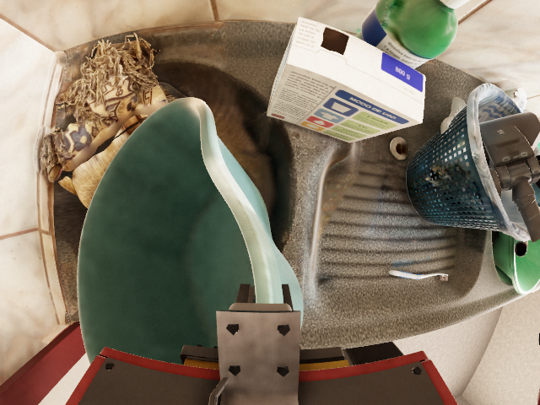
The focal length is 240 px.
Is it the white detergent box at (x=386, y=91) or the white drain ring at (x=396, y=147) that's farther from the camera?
white drain ring

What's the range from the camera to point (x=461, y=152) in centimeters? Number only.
26.9

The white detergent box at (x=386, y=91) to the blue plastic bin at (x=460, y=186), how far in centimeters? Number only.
22.3

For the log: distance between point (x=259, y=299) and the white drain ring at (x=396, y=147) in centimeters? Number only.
47.0

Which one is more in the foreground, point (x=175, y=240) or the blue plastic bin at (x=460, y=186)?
blue plastic bin at (x=460, y=186)

